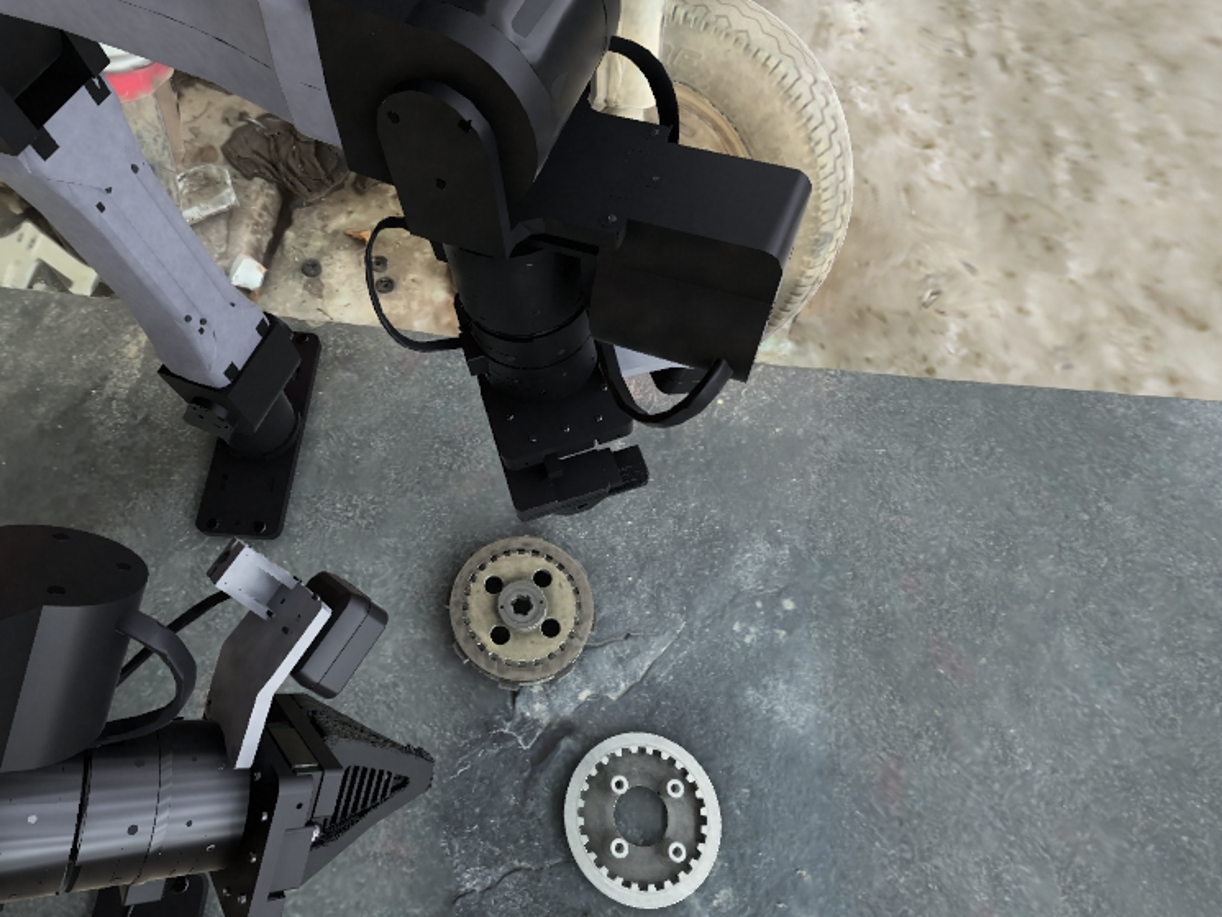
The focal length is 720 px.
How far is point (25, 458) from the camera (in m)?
0.62
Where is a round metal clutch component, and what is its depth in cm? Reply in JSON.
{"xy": [520, 543], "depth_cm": 57.0}
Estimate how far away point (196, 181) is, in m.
1.11
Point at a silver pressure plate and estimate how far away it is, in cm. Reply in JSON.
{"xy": [678, 788], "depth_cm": 49.8}
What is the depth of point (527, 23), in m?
0.18
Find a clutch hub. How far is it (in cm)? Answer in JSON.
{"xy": [514, 573], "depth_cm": 56.1}
